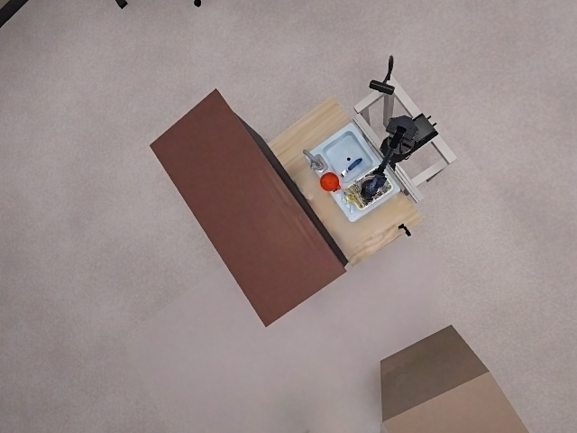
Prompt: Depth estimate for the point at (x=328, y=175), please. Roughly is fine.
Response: It's roughly 1.6 m from the lens.

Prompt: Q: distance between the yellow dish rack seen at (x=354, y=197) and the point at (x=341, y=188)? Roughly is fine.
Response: The distance is about 0.1 m.

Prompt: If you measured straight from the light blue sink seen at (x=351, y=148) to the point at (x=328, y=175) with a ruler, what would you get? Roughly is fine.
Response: My estimate is 0.2 m.

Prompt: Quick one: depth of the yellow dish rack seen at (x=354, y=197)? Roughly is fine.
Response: It's about 1.6 m away.

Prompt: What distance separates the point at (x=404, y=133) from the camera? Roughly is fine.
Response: That's 1.2 m.

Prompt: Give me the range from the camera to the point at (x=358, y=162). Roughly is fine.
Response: I'd say 1.6 m.

